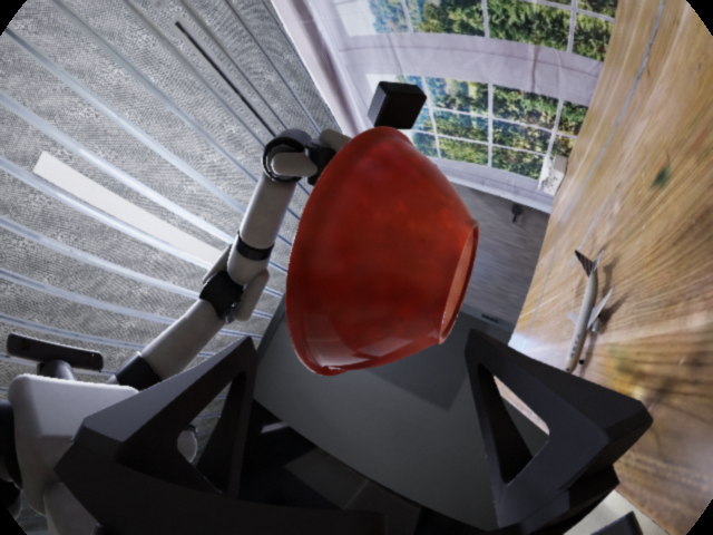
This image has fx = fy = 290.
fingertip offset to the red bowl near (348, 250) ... 0.5cm to the left, 3.3cm up, 2.2cm forward
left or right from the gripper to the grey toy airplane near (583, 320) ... Right
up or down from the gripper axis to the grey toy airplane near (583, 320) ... Down
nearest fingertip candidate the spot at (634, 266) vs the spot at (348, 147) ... The spot at (348, 147)
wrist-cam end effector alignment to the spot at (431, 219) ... 3.3cm to the right, 4.2cm up
